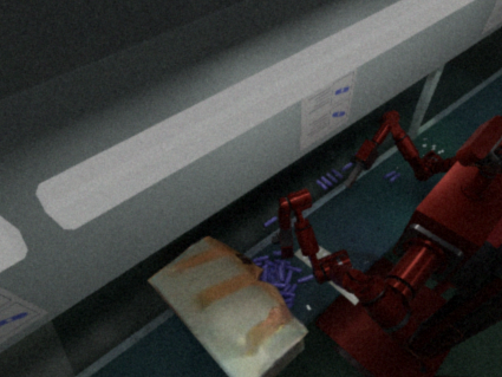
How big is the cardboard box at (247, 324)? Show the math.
Real span ≈ 52.4 cm
Edge pixels: (185, 250), (284, 368)
Span in pixels = √((284 - 185)² + (368 - 250)²) = 154 px
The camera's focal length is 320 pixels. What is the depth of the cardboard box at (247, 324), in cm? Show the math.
Depth = focal length · real span / span in pixels = 320 · 52.4 / 154 = 108.9 cm
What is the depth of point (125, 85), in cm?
51.8
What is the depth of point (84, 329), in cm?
121.3
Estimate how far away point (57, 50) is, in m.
0.860
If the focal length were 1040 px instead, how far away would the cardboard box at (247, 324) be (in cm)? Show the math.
Depth = focal length · real span / span in pixels = 1040 · 52.4 / 154 = 353.9 cm
